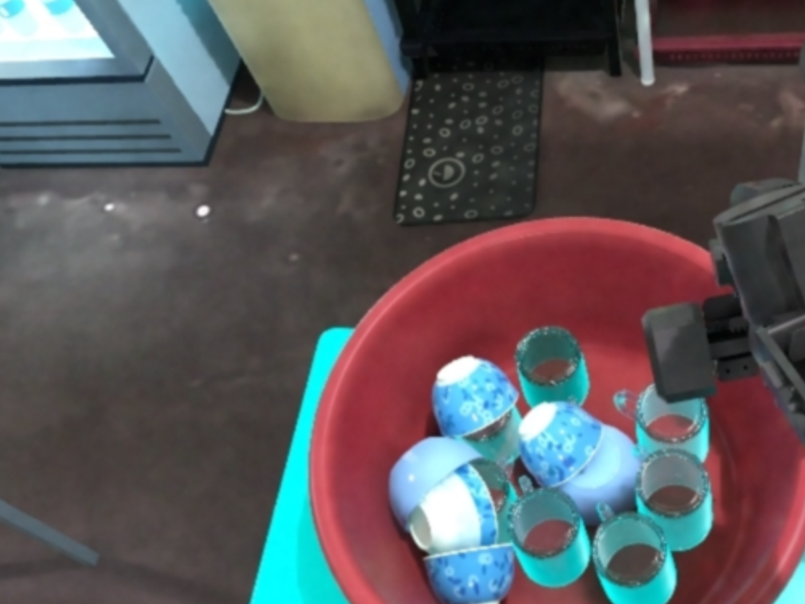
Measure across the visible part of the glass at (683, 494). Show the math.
True size ≈ 6.0 cm
Edges: (636, 499), (710, 492)
Size in the image = √((710 - 636)² + (499 - 492)²) = 74 px
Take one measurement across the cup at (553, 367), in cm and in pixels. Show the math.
True size ≈ 6.3 cm
Edges: (517, 367), (584, 367)
Size in the image = 584 - 517 = 67 px
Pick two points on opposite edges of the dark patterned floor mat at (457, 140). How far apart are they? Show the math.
True size ≈ 29.8 cm
Edges: (403, 137), (539, 145)
Size in the image = √((539 - 403)² + (145 - 137)²) = 136 px
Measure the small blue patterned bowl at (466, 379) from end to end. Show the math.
True size ≈ 7.3 cm
Edges: (434, 411), (505, 376)
Size in the image = √((505 - 434)² + (411 - 376)²) = 79 px
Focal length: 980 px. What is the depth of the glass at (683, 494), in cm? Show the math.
Depth = focal length · true size / size in the image = 980 · 6.0 / 74 = 79.5 cm
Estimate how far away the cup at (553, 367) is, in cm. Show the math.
Depth = focal length · true size / size in the image = 980 · 6.3 / 67 = 92.1 cm
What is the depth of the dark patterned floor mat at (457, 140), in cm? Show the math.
Depth = focal length · true size / size in the image = 980 · 29.8 / 136 = 214.7 cm
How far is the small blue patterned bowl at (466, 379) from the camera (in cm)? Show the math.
Depth = focal length · true size / size in the image = 980 · 7.3 / 79 = 90.6 cm
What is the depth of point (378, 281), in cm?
191.7
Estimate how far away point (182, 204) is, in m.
2.108
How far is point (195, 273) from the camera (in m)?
2.006
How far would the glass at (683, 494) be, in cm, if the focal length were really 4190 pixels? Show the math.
Depth = focal length · true size / size in the image = 4190 · 6.0 / 74 = 339.7 cm
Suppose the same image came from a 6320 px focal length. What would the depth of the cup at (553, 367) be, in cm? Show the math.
Depth = focal length · true size / size in the image = 6320 · 6.3 / 67 = 594.3 cm
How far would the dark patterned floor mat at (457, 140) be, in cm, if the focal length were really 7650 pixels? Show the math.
Depth = focal length · true size / size in the image = 7650 · 29.8 / 136 = 1676.2 cm
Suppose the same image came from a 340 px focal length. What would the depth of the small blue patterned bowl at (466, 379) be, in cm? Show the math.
Depth = focal length · true size / size in the image = 340 · 7.3 / 79 = 31.4 cm
